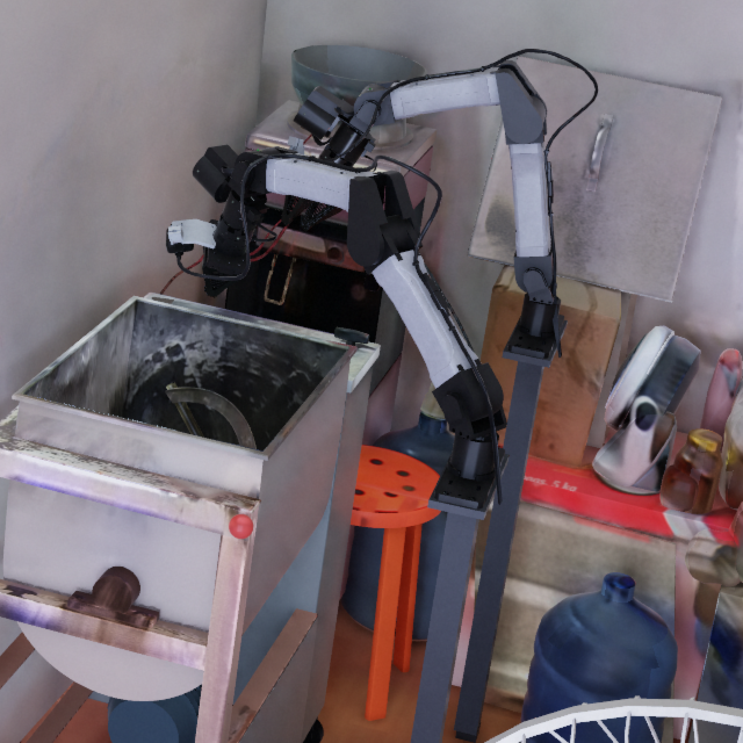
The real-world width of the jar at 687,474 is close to 0.10 m.
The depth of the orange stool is 3.81 m.
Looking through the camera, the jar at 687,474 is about 3.76 m away.
